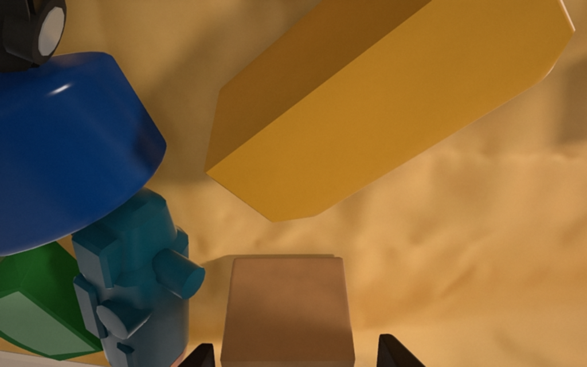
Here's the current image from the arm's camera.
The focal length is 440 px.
1. How far apart are the jaw tips and pixel (x=194, y=135), in metres?
0.059 metres.
2. side-to-side offset of pixel (x=179, y=85) from fingertips
Report lengths in metres.
0.024 metres left.
3. Does pixel (x=487, y=214) lie left or right of the jaws?
Right.
4. By how much should the gripper move forward to bring its tips level with pixel (x=487, y=214), in metres?
0.015 metres.
